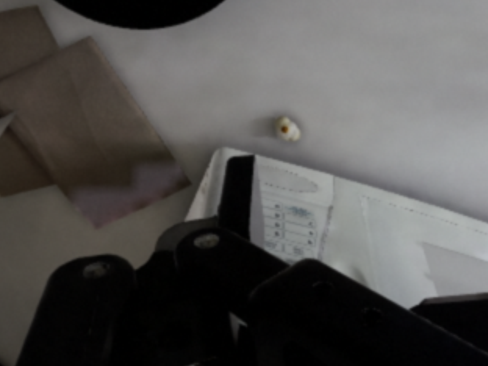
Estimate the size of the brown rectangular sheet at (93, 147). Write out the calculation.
Real span ≈ 16.2 cm
Edge pixels: (36, 64), (136, 210)
Apparent span = sqrt((136 - 36)^2 + (210 - 64)^2) = 177 px
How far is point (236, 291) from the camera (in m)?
0.097
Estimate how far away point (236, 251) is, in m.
0.107
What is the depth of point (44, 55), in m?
0.501
